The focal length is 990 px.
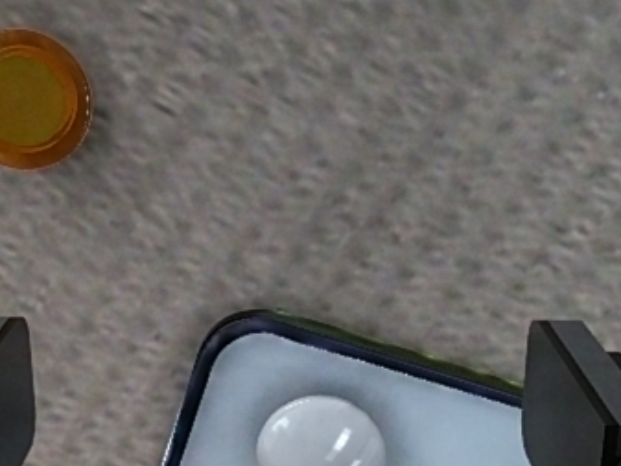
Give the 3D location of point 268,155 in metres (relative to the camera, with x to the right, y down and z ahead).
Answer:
(-0.009, -0.017, 0.215)

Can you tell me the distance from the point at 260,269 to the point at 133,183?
0.113ft

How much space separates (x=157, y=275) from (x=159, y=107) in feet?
0.13

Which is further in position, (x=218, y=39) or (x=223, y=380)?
(x=223, y=380)

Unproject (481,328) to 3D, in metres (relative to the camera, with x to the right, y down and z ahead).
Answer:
(0.039, 0.022, 0.228)

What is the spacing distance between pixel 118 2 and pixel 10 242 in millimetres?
60

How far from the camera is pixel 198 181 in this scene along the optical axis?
217 millimetres

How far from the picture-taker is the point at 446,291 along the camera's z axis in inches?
8.87

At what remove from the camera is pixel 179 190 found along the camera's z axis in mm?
218

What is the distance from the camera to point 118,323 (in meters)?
0.23

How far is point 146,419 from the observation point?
0.24 m

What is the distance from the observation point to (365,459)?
22.2 centimetres

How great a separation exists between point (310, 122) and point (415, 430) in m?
0.08

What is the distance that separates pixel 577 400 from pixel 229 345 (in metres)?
0.11

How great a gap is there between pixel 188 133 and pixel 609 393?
117 millimetres

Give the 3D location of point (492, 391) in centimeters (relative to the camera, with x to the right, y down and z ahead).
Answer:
(4.1, 3.6, 22.6)

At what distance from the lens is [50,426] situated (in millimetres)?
237

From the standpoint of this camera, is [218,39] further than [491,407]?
No

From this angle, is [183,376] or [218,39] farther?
[183,376]

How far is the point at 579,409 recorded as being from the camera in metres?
0.12

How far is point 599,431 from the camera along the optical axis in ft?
0.38
